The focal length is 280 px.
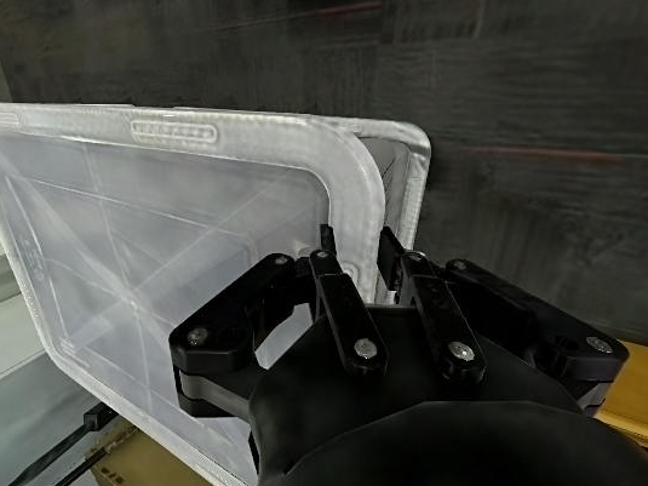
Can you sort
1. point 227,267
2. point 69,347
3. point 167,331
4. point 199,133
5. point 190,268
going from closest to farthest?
point 199,133 → point 227,267 → point 190,268 → point 167,331 → point 69,347

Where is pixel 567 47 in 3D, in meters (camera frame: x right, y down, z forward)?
(0.479, -0.391, 0.523)

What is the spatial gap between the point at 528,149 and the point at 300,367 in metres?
0.753

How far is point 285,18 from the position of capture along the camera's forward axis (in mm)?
686

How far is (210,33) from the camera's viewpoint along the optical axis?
2.563 feet

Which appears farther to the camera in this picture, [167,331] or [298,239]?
[167,331]

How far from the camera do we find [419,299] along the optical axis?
9.9 cm

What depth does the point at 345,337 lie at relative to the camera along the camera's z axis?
0.080 meters

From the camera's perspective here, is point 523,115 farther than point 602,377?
Yes

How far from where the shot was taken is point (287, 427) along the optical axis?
2.56 inches

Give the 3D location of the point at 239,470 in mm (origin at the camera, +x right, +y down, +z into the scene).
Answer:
(-104, 266, 363)

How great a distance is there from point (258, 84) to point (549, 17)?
70.7 centimetres

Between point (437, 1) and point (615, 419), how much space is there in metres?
0.874

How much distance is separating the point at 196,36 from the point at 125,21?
345 millimetres

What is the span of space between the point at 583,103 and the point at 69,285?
975 mm

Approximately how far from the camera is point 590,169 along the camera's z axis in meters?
0.594

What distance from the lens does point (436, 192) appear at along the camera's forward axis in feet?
2.392

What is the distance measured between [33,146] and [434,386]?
0.433 meters

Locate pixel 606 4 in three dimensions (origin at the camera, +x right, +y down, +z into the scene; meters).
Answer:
(0.518, -0.444, 0.480)

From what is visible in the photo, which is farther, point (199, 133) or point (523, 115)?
point (523, 115)

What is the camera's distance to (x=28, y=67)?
3.892 feet

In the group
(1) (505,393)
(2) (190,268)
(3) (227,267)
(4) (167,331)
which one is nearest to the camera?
(1) (505,393)

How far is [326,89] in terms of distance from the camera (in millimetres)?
723
